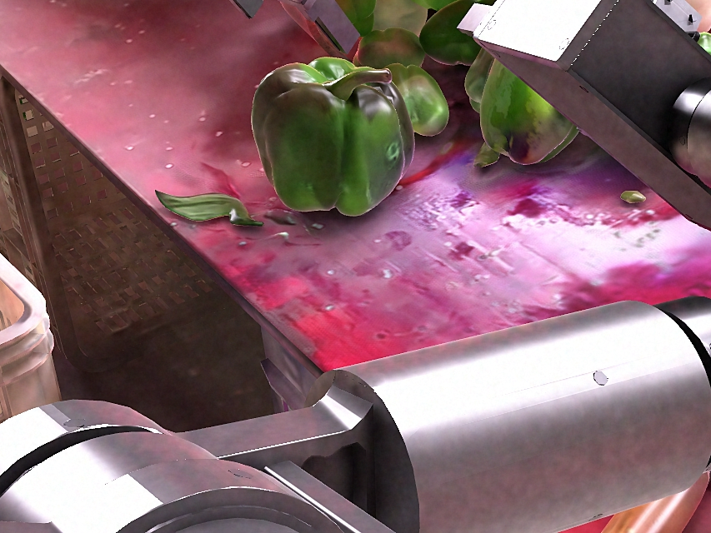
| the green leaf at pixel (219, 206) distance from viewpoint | 111 centimeters |
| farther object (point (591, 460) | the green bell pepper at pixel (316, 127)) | the green bell pepper at pixel (316, 127) |
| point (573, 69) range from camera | 64 centimeters |
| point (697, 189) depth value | 68 centimeters |
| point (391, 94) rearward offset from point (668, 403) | 62 centimeters |
